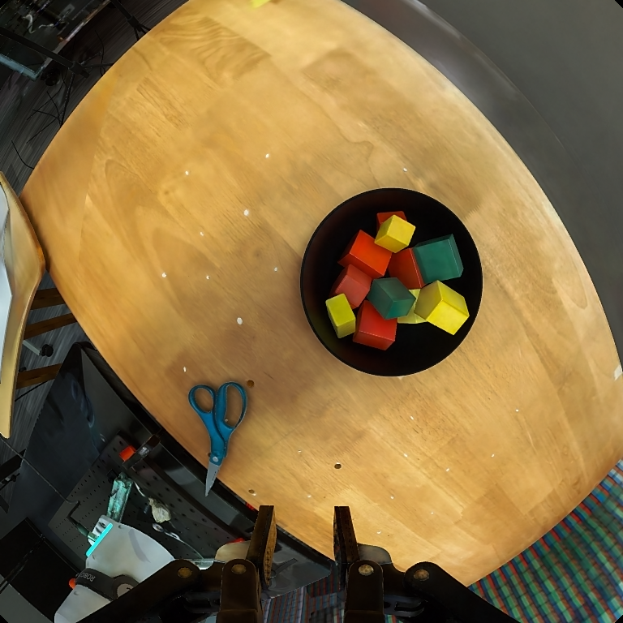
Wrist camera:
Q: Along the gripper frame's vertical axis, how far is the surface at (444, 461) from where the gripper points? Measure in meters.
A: The gripper's vertical error to the surface at (444, 461), expressed in its own frame, is 0.117 m down.
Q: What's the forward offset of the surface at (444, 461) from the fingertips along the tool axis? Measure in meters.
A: About 0.229 m along the axis.
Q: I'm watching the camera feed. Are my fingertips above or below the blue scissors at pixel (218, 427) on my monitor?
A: The fingertips appear below the blue scissors at pixel (218, 427) in the image.
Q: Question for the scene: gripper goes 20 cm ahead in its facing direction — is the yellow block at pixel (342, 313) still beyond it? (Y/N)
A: N
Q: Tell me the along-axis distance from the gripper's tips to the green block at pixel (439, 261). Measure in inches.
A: Something like 5.8 in.
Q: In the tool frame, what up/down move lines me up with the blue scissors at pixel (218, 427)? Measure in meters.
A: The gripper's vertical error to the blue scissors at pixel (218, 427), expressed in its own frame, is 0.055 m down.
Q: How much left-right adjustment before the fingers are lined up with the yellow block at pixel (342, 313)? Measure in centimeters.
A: I'd say 3.1 cm right.
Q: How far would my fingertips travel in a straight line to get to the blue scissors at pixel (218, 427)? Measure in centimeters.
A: The blue scissors at pixel (218, 427) is 26.0 cm away.
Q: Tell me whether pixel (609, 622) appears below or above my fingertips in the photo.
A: Pixel (609, 622) appears below the fingertips in the photo.
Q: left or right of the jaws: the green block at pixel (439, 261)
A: Right, no doubt.
